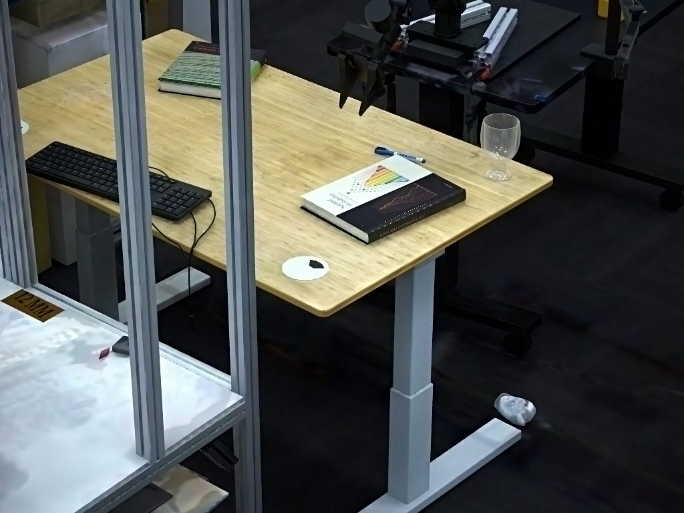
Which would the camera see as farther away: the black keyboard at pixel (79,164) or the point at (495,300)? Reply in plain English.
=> Between the black keyboard at pixel (79,164) and the point at (495,300), the more distant from the lens is the point at (495,300).
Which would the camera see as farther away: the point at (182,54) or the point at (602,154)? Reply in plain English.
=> Between the point at (182,54) and the point at (602,154), the more distant from the lens is the point at (602,154).
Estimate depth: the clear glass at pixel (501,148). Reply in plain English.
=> In this image, the depth of the clear glass at pixel (501,148) is roughly 3.88 meters.
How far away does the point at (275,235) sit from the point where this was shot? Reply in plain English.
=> The camera's distance to the point at (275,235) comes out to 3.73 meters.
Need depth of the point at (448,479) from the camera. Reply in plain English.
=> The depth of the point at (448,479) is 4.16 meters.
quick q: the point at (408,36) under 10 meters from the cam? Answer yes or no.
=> Yes.
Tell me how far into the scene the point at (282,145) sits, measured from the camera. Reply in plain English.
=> The distance from the camera to the point at (282,145) is 4.09 meters.
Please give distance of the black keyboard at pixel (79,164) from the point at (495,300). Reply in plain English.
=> The 3D distance between the black keyboard at pixel (79,164) and the point at (495,300) comes to 1.26 meters.
